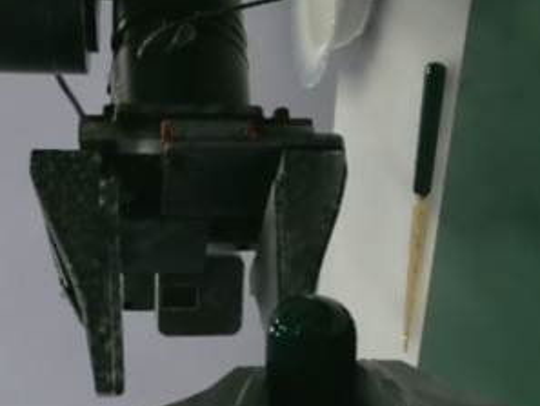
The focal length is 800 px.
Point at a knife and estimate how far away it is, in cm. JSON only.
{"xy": [431, 75], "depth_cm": 47.8}
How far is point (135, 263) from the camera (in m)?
0.34
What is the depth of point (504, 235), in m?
0.40
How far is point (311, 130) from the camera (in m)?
0.28
